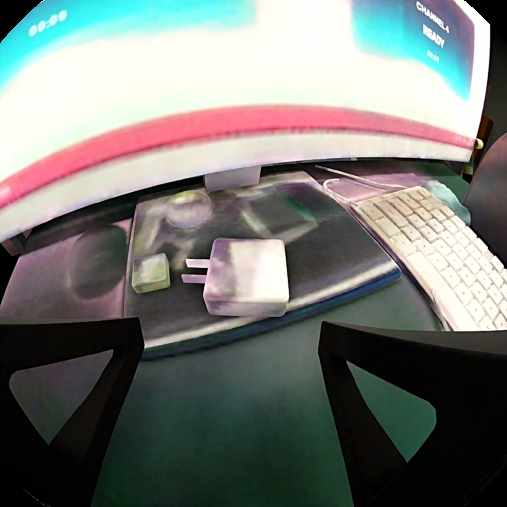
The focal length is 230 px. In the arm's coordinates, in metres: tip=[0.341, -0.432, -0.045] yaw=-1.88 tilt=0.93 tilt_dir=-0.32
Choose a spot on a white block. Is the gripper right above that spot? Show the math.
White block: at (233, 271)
Where the gripper would land: (234, 367)
Error right in the picture: about -0.001 m
Error up in the picture: about 0.047 m
Picture right, in the arm's axes = (cos(yaw), sin(yaw)) = (cos(-1.88), sin(-1.88)) = (-0.304, -0.953)
Picture up, in the arm's axes = (-sin(yaw), cos(yaw)) = (0.953, -0.304)
Move = error right * picture right + error up * picture up = -0.001 * (-0.304, -0.953) + 0.047 * (0.953, -0.304) = (0.045, -0.013) m
Goal = tip + move = (0.341, -0.432) + (0.045, -0.013) = (0.386, -0.445) m
Length of the move = sqrt(0.045^2 + (-0.013)^2) = 0.047 m
Lined up (within 0.02 m)? 0.047 >= 0.02, so no
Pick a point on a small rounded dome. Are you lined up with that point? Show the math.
Small rounded dome: at (187, 215)
Where the gripper would land: (234, 367)
Error right in the picture: about -0.042 m
Error up in the picture: about 0.108 m
Picture right, in the arm's axes = (cos(yaw), sin(yaw)) = (cos(-1.88), sin(-1.88)) = (-0.304, -0.953)
Picture up, in the arm's axes = (-sin(yaw), cos(yaw)) = (0.953, -0.304)
Move = error right * picture right + error up * picture up = -0.042 * (-0.304, -0.953) + 0.108 * (0.953, -0.304) = (0.116, 0.007) m
Goal = tip + move = (0.341, -0.432) + (0.116, 0.007) = (0.457, -0.425) m
Length of the move = sqrt(0.116^2 + 0.007^2) = 0.116 m
Lined up (within 0.02 m)? 0.116 >= 0.02, so no
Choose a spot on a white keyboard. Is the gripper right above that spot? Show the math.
White keyboard: at (411, 223)
Where the gripper would land: (234, 367)
Error right in the picture: about 0.165 m
Error up in the picture: about 0.114 m
Picture right, in the arm's axes = (cos(yaw), sin(yaw)) = (cos(-1.88), sin(-1.88)) = (-0.304, -0.953)
Picture up, in the arm's axes = (-sin(yaw), cos(yaw)) = (0.953, -0.304)
Move = error right * picture right + error up * picture up = 0.165 * (-0.304, -0.953) + 0.114 * (0.953, -0.304) = (0.058, -0.192) m
Goal = tip + move = (0.341, -0.432) + (0.058, -0.192) = (0.399, -0.624) m
Length of the move = sqrt(0.058^2 + (-0.192)^2) = 0.201 m
Lined up (within 0.02 m)? 0.201 >= 0.02, so no
